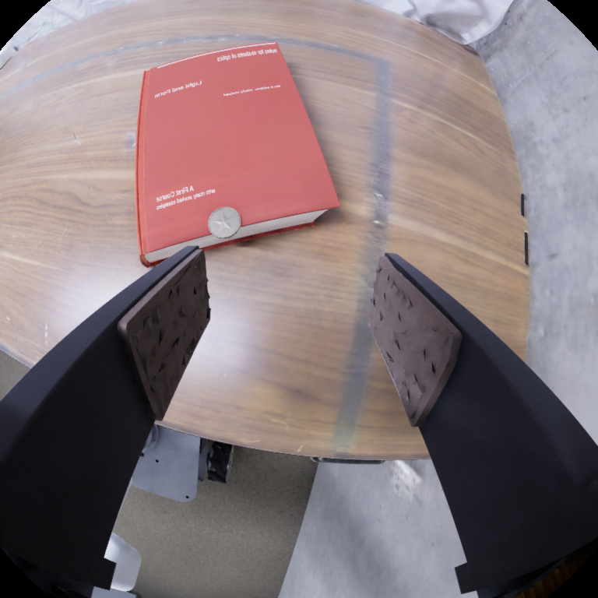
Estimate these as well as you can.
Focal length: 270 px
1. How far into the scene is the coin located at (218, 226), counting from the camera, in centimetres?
18.1 cm
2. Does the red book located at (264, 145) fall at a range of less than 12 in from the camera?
Yes
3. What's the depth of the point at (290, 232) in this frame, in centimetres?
22.5 cm
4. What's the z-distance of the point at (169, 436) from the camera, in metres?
0.726 m
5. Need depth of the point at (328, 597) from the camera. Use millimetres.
459 mm
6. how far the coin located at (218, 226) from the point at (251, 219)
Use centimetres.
2.5 cm
